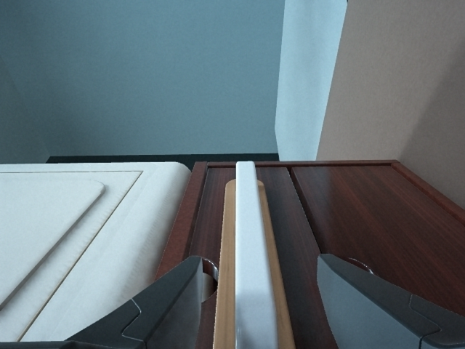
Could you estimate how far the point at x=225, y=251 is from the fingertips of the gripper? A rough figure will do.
7 centimeters.
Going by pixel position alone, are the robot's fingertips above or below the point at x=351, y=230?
Below.
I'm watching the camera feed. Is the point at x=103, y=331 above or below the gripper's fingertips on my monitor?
Below.
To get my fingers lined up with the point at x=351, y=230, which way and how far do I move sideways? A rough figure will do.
Right by 7 centimeters.
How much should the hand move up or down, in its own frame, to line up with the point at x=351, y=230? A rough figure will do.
Down by 3 centimeters.
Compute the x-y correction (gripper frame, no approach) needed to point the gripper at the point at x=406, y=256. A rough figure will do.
Right by 9 centimeters, down by 3 centimeters.
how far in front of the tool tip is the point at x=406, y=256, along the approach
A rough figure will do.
7 centimeters.
